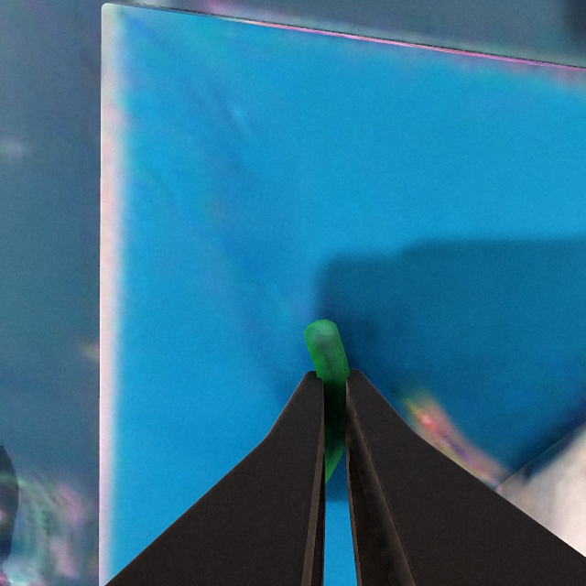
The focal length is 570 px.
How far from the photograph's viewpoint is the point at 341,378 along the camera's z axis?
105mm

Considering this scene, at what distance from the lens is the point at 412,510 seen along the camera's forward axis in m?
0.059

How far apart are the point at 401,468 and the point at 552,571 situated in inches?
0.87

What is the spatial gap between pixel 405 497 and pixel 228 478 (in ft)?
0.068

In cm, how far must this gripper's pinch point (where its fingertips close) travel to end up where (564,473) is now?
5.3

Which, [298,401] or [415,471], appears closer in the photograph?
[415,471]

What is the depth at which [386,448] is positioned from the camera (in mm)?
74

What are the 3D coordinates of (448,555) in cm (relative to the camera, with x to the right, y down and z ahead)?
(1.4, 2.4, 5.1)

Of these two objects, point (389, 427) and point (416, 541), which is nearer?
point (416, 541)

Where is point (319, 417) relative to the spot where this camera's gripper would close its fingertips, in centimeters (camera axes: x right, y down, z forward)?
(-0.4, -0.2, -3.0)

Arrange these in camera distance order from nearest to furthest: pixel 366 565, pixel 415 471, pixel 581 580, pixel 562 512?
pixel 581 580 < pixel 415 471 < pixel 366 565 < pixel 562 512

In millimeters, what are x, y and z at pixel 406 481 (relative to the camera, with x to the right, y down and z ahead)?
(13, 22, 65)

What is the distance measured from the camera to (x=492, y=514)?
2.28 inches

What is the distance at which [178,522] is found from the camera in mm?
58

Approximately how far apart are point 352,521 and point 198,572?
58 millimetres

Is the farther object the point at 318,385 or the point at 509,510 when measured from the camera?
the point at 318,385

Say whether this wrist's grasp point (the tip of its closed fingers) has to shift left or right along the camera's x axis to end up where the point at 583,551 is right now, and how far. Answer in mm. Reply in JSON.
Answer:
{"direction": "right", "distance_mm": 47}

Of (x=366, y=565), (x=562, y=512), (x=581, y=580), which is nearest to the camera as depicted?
(x=581, y=580)

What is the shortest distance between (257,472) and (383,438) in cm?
1.9

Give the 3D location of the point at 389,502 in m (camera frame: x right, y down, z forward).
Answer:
(0.010, 0.022, 0.061)

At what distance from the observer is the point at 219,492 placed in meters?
0.064

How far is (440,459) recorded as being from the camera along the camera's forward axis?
7.1cm

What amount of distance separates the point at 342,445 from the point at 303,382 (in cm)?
2.0

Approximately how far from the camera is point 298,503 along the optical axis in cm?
6.1

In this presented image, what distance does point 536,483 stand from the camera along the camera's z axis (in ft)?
0.414

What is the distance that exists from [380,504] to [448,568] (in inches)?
0.66
